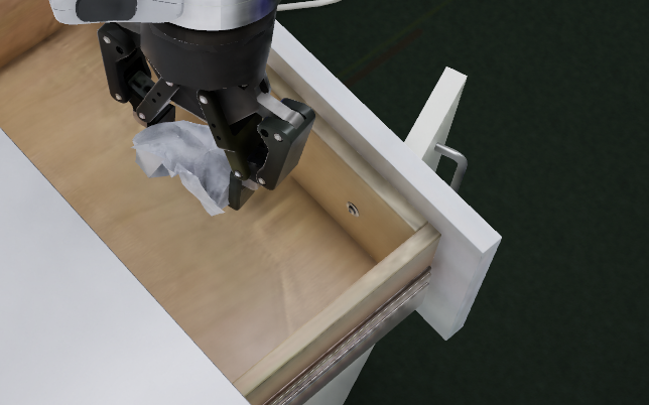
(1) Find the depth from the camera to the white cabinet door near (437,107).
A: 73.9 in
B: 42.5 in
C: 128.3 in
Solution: B
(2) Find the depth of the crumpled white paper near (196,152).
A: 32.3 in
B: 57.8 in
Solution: A
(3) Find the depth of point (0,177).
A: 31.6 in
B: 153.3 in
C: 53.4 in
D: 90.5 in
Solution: A
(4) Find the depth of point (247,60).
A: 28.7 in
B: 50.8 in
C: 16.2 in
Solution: A
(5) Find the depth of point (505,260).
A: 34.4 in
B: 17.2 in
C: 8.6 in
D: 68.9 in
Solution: D
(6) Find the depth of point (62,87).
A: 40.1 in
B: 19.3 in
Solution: A
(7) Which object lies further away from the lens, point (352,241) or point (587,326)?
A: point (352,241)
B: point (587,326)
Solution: B
